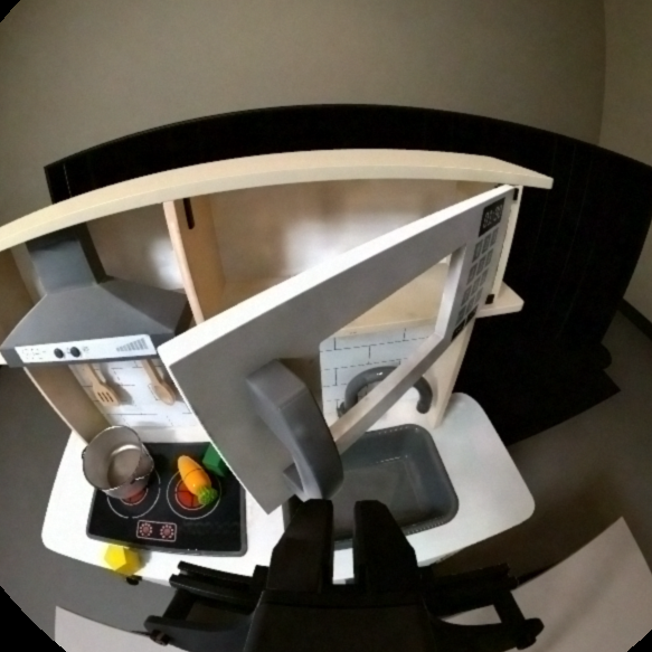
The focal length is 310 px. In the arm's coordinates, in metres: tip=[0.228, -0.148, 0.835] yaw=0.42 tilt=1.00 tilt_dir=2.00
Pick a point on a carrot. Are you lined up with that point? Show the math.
Carrot: pixel (205, 492)
Where the gripper would land if lowered straight down: (348, 592)
Offset right in the picture ≈ -0.190 m
Offset up in the picture ≈ 0.094 m
Picture right, in the arm's axes = (cos(yaw), sin(yaw)) = (cos(0.42), sin(0.42)) = (0.913, 0.408)
Picture up, in the arm's axes = (-sin(yaw), cos(yaw)) = (-0.408, 0.913)
Move = offset right × picture right + offset up × picture up = -0.190 × (0.913, 0.408) + 0.094 × (-0.408, 0.913) = (-0.212, 0.008) m
New position = tip + move = (0.228, -0.148) + (-0.212, 0.008) = (0.016, -0.140) m
Distance to move = √((-0.212)² + 0.008²) = 0.212 m
Lined up (within 0.02 m)? 0.212 ≥ 0.02, so no
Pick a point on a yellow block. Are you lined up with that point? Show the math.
Yellow block: pixel (119, 556)
Where the gripper would land if lowered straight down: (348, 592)
Offset right in the picture ≈ -0.295 m
Offset up in the picture ≈ -0.036 m, ignoring height (the point only appears above the landing spot because of the viewpoint)
Picture right, in the arm's axes = (cos(yaw), sin(yaw)) = (cos(0.42), sin(0.42)) = (0.913, 0.408)
Picture up, in the arm's axes = (-sin(yaw), cos(yaw)) = (-0.408, 0.913)
Move = offset right × picture right + offset up × picture up = -0.295 × (0.913, 0.408) + (-0.036) × (-0.408, 0.913) = (-0.255, -0.153) m
New position = tip + move = (0.228, -0.148) + (-0.255, -0.153) = (-0.027, -0.301) m
Distance to move = √((-0.255)² + (-0.153)²) = 0.297 m
Lined up (within 0.02 m)? 0.297 ≥ 0.02, so no
